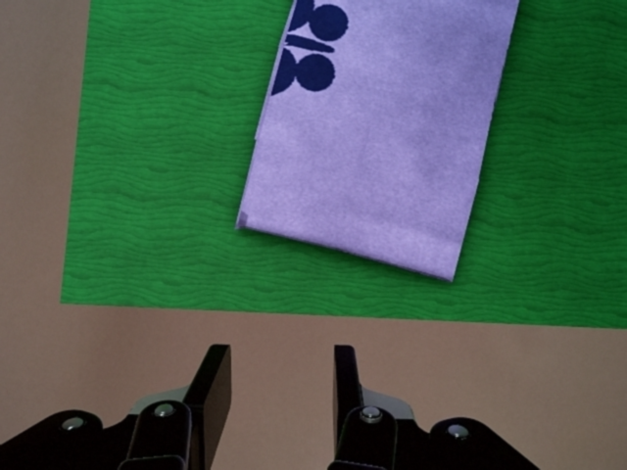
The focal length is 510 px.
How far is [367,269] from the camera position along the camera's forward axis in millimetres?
360

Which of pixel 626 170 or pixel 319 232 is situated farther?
pixel 626 170

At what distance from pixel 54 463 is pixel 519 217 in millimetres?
338

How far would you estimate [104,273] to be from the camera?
35.5 cm

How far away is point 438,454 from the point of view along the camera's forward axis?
106mm

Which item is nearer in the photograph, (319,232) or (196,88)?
(319,232)

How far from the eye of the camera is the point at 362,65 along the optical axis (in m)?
0.363

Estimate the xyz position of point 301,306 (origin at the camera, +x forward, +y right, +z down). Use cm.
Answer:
(35.6, -0.9, 5.1)

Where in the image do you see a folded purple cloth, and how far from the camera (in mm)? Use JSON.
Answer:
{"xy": [424, 70], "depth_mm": 365}

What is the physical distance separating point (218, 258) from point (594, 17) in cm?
33.6

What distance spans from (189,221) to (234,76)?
0.368 feet

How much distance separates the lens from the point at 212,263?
1.174 ft

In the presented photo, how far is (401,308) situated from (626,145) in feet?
0.681

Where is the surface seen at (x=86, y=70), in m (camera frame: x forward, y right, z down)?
(0.371, -0.166, -0.120)

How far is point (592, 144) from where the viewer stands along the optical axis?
0.374m

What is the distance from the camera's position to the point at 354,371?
14.0 cm

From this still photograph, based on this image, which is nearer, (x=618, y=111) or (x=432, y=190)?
(x=432, y=190)

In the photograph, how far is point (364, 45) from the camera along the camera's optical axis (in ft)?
1.196
